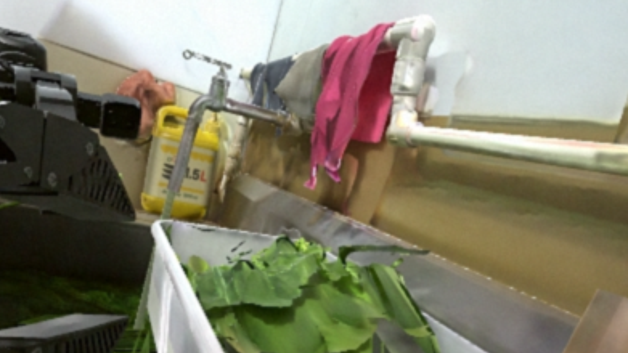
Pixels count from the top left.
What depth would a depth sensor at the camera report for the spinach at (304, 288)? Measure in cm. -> 29.7 cm.
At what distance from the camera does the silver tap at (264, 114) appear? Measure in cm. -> Approximately 63.8 cm.
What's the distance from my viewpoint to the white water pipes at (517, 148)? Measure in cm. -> The depth is 33.8 cm.
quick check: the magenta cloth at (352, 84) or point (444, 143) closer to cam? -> Looks like point (444, 143).
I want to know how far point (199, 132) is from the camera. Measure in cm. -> Somewhere near 87.3 cm.
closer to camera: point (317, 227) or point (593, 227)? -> That would be point (593, 227).
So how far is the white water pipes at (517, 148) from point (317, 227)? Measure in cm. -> Just about 29.3 cm.
